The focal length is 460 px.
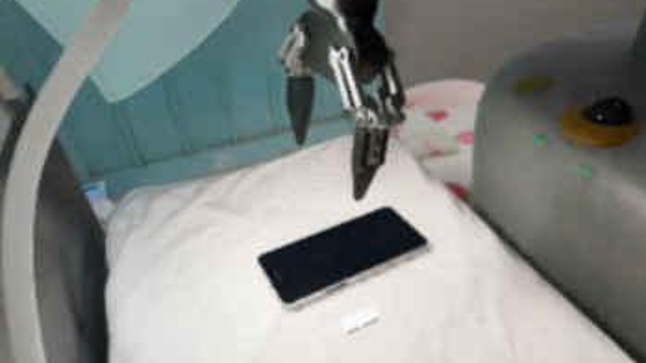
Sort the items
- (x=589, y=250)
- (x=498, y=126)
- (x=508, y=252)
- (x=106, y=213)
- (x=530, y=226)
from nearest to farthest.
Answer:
(x=589, y=250), (x=508, y=252), (x=530, y=226), (x=498, y=126), (x=106, y=213)

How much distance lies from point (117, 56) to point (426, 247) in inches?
12.05

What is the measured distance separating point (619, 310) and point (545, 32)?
1320 millimetres

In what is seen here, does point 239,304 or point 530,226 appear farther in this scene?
point 530,226

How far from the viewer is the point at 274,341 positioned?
363mm

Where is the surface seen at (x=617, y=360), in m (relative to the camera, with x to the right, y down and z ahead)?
(0.217, 0.131, 0.311)

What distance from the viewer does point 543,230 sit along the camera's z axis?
434 mm

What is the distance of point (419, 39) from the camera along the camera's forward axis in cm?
134.8

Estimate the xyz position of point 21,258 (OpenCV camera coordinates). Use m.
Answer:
(-0.110, 0.029, 0.175)

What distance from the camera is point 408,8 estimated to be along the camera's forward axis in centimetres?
129.3

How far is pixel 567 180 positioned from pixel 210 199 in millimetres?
382

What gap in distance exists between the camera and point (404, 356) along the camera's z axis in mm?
337

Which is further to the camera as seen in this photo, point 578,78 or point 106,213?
point 106,213

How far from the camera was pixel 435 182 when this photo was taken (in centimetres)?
53.3

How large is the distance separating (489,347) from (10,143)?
1.589ft

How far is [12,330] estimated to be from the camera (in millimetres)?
173

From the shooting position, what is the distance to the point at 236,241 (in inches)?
18.81

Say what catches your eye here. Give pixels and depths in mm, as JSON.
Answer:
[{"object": "white pillow", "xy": [226, 341], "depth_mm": 369}, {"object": "smartphone", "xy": [350, 243], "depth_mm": 441}]
